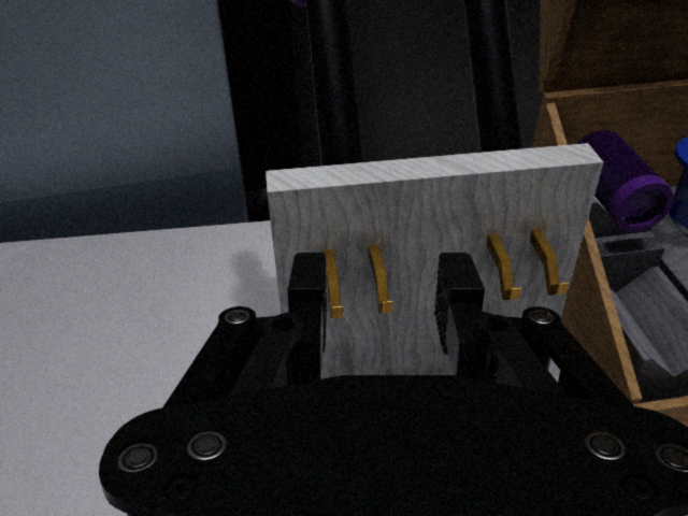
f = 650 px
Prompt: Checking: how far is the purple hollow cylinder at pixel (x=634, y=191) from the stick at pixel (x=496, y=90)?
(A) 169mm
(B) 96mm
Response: B

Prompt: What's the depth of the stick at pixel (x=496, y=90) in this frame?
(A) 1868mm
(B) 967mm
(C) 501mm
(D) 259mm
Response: D

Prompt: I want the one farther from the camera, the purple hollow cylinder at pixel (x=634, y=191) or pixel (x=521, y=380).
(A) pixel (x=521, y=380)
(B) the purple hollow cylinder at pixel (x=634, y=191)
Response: B

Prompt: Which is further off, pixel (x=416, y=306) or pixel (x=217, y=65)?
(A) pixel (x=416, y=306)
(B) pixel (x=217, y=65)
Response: B

